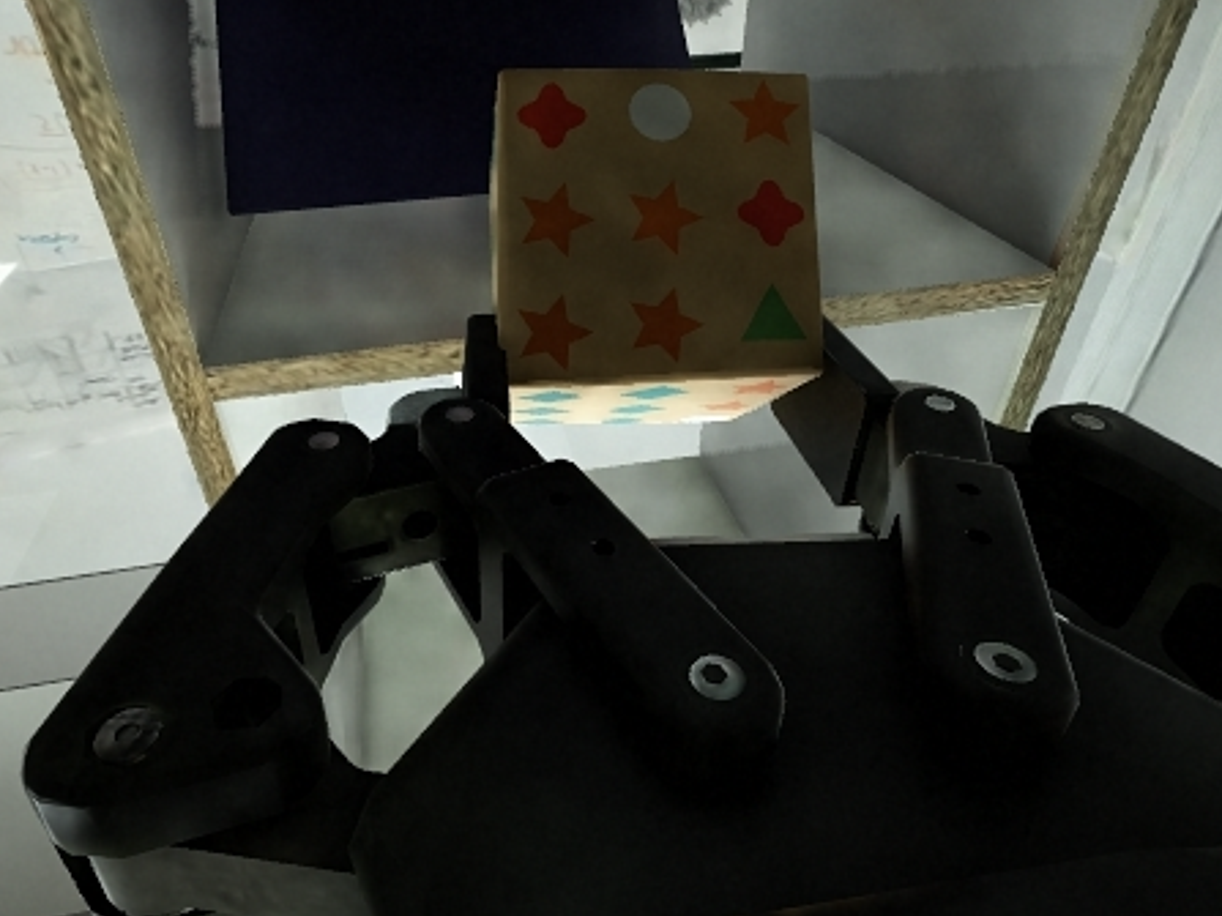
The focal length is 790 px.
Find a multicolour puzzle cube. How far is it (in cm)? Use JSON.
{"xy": [627, 198], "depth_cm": 13.9}
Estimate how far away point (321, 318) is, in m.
0.264
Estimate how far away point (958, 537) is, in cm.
8.2
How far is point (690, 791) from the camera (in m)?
0.064
